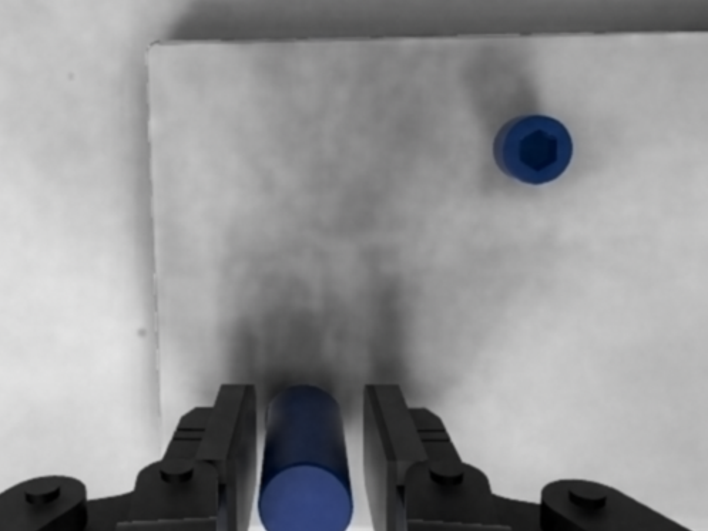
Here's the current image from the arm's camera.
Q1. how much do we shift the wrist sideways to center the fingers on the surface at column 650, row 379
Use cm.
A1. Right 7.1 cm

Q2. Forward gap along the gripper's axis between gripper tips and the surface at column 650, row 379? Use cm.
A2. About 1.2 cm

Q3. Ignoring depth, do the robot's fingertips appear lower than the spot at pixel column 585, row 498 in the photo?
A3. No

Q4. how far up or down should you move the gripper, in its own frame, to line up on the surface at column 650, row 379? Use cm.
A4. Up 1.0 cm

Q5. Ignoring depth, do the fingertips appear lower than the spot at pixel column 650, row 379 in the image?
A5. Yes

